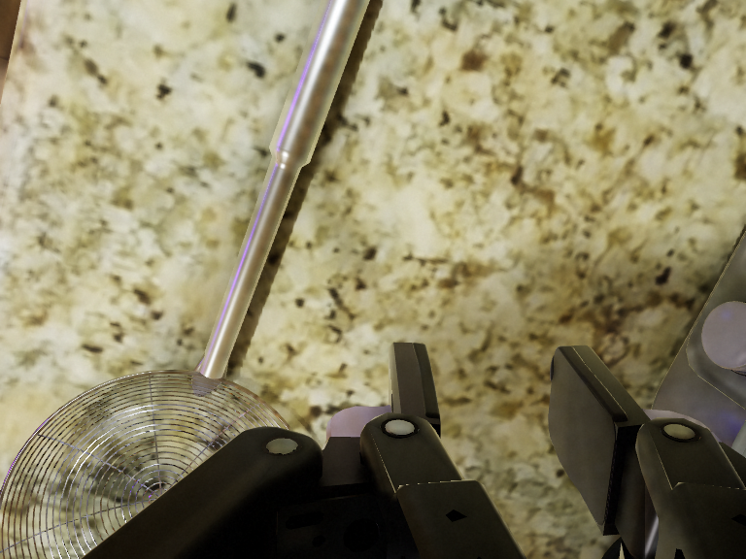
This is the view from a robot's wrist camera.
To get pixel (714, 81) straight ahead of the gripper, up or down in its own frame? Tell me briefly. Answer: You'd move up.
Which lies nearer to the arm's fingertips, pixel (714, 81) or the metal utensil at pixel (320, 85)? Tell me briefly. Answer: The metal utensil, it's closer.
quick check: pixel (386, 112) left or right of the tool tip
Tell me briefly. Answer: Left.
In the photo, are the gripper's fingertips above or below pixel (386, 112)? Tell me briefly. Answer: The gripper's fingertips appear below pixel (386, 112) in the photo.
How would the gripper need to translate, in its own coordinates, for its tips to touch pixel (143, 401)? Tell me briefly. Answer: I'd say 12.7 cm left, 9.2 cm down and 18.5 cm forward.
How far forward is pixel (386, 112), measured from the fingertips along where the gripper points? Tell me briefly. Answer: 18.8 cm.
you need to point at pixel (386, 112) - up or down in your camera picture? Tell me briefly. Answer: Move up in the image.
